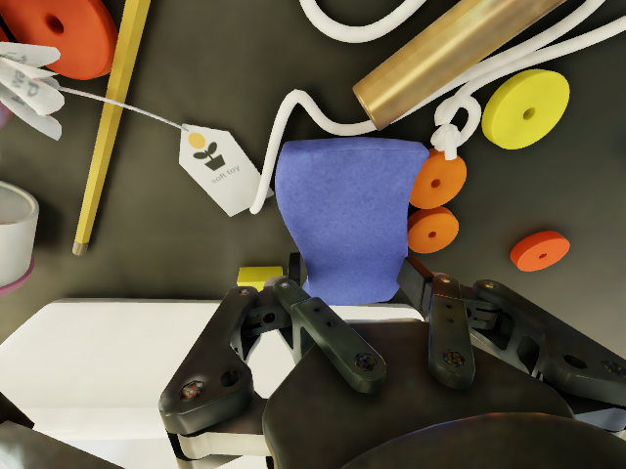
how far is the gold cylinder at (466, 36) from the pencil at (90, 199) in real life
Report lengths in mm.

197 millimeters

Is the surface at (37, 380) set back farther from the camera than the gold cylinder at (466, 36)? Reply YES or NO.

YES

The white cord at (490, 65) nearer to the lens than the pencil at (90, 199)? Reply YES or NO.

YES

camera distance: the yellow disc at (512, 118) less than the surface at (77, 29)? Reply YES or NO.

NO

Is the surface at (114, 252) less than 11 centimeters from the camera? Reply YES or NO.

NO

